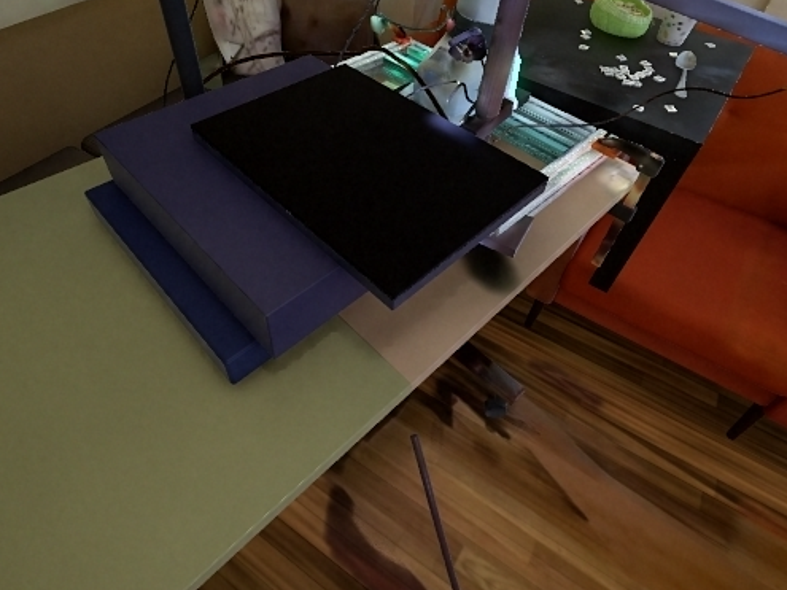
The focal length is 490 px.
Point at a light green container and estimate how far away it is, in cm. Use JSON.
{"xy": [619, 19], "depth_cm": 119.0}
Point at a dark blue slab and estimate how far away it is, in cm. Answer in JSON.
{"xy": [124, 229], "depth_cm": 62.5}
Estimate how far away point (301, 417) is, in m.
0.52
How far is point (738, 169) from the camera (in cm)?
143.0
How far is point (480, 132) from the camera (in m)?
0.70
